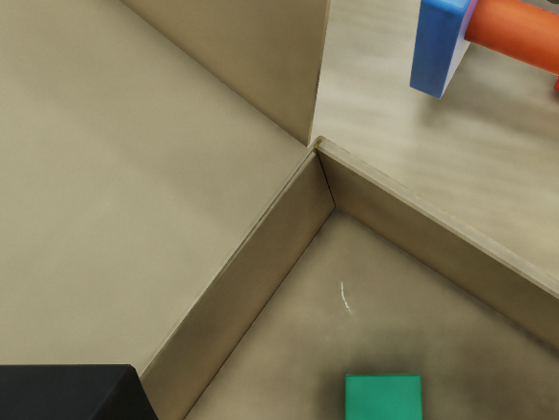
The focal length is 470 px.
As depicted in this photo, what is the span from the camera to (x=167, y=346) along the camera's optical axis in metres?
0.15

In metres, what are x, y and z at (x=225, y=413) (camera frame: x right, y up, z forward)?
(-0.018, -0.079, 0.201)

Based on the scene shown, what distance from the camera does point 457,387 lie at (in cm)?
18.5

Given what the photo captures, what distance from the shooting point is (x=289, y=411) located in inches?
7.71

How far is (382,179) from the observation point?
143 millimetres

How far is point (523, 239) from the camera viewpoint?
19.6 centimetres

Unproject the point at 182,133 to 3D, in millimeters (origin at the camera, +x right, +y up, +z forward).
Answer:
(-27, 24, 148)

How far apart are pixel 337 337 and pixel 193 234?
8.5cm

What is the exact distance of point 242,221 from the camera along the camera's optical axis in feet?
0.49

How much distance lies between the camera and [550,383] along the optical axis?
178mm

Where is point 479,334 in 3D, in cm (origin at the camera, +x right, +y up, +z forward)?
(8.4, -5.1, 18.8)

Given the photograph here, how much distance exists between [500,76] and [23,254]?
0.21 m

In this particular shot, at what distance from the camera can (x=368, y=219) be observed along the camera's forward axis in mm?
192

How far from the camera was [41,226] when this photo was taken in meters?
0.14
